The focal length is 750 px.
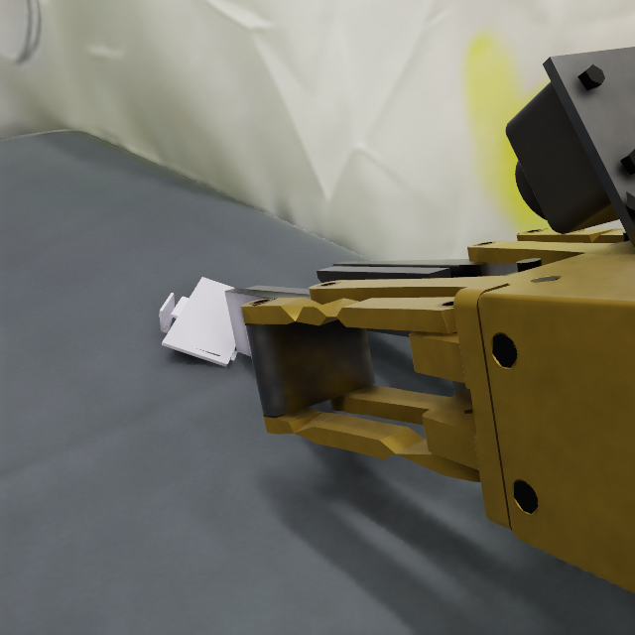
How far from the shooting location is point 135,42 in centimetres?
36.9

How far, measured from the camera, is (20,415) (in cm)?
23.0

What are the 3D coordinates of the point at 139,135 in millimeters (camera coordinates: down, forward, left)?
(-107, 439, 104)

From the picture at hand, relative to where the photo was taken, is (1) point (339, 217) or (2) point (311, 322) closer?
(2) point (311, 322)

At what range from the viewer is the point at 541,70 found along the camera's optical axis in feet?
0.825

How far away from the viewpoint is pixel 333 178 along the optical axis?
1.091 feet

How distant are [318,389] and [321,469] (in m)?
0.041

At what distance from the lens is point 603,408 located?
0.312 ft

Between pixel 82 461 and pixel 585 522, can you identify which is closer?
pixel 585 522

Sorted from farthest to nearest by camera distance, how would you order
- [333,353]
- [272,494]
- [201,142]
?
[201,142]
[272,494]
[333,353]

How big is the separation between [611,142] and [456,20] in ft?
0.582

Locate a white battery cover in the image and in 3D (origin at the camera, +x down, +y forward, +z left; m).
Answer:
(206, 312), at (-0.002, 0.276, 0.041)

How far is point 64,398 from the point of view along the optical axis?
0.780 ft

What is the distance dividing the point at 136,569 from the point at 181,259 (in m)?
0.171

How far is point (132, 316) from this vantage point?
0.930ft

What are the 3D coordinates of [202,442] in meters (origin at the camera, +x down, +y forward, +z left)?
(0.037, 0.221, 0.034)

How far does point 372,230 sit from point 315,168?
0.128 ft

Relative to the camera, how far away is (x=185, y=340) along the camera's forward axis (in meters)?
0.257
